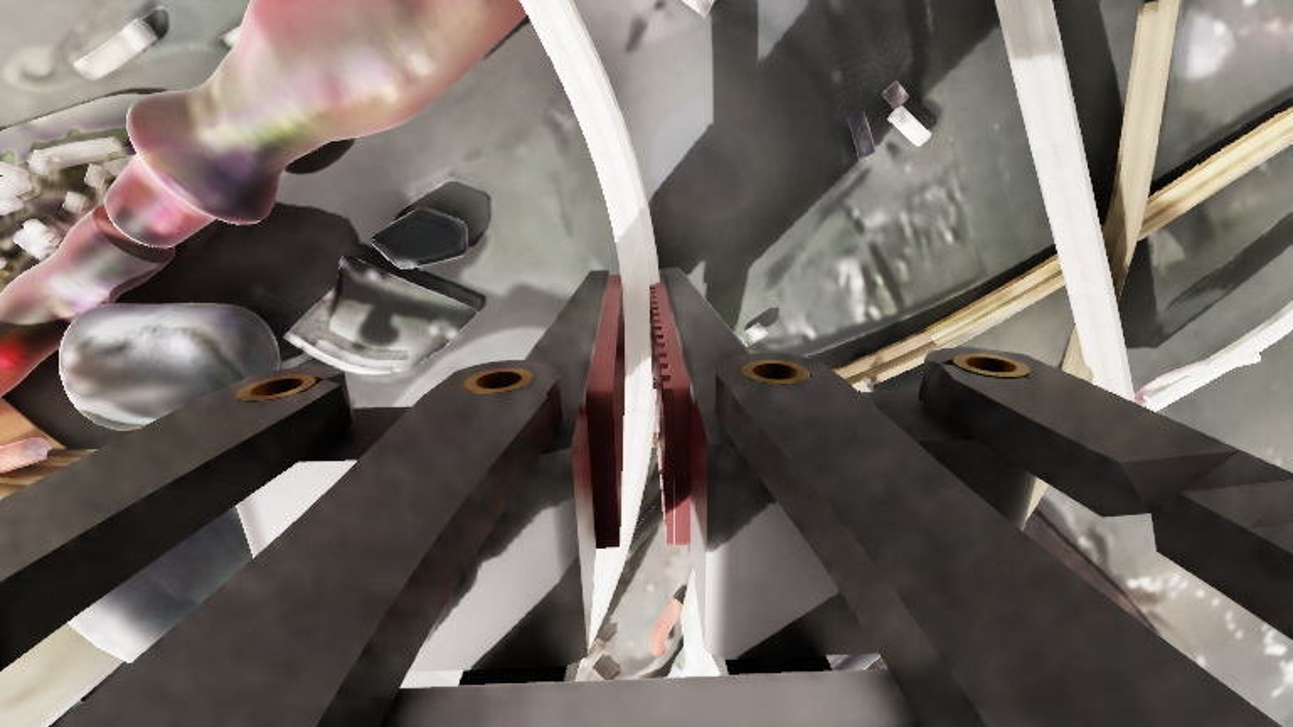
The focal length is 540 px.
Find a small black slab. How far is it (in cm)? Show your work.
Position in the image: (408, 238)
Edge pixels: (375, 246), (467, 228)
Apparent size = sqrt((467 - 375)**2 + (246 - 228)**2) = 94 px
Actual size ~ 2.2 cm
Depth = focal length * actual size / apparent size = 540 * 2.2 / 94 = 12.6 cm
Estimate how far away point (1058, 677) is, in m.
0.020
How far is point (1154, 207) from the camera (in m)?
0.137
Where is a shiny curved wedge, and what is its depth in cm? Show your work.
Position in the image: (411, 323)
Edge pixels: (358, 374), (400, 277)
Apparent size = sqrt((400 - 358)**2 + (374 - 277)**2) = 106 px
Actual size ~ 2.6 cm
Depth = focal length * actual size / apparent size = 540 * 2.6 / 106 = 13.2 cm
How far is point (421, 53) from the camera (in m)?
0.101
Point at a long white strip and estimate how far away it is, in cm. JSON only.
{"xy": [1046, 108], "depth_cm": 11.8}
